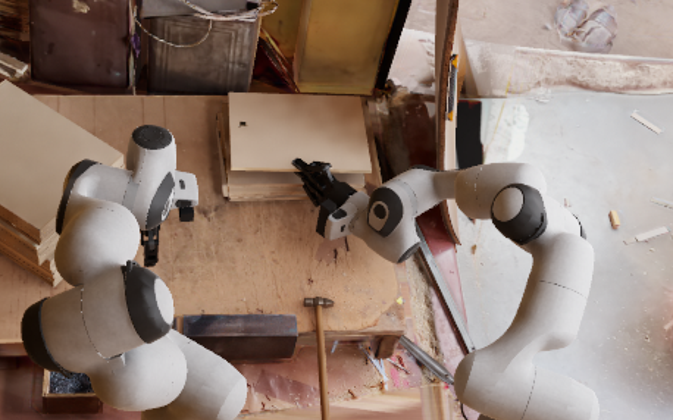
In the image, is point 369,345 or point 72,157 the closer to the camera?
point 72,157

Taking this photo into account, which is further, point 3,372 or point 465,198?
point 3,372

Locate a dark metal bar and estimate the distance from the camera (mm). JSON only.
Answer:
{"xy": [266, 337], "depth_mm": 2423}

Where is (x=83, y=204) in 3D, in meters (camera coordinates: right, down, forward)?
(-0.392, -0.008, 1.795)

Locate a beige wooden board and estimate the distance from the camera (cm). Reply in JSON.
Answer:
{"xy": [300, 125], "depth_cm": 269.8}

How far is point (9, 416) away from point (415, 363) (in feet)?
2.857

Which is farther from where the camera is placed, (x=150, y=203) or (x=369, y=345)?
(x=369, y=345)

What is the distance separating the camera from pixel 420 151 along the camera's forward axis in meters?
2.984

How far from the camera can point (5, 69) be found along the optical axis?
2.869 metres

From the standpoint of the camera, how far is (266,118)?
2.701m

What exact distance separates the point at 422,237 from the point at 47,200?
0.928m

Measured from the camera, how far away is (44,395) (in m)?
2.328

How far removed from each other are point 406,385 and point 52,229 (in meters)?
0.837

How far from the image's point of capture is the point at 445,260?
2.784 metres

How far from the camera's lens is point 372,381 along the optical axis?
8.363 feet

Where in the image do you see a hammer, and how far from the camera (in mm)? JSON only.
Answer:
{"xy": [322, 370], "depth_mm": 2386}

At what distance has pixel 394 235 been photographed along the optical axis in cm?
244.8

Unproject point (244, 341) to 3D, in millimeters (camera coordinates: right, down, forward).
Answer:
(-191, 274, 2428)

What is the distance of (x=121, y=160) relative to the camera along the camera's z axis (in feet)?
7.835

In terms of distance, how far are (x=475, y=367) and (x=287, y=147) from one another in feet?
2.758
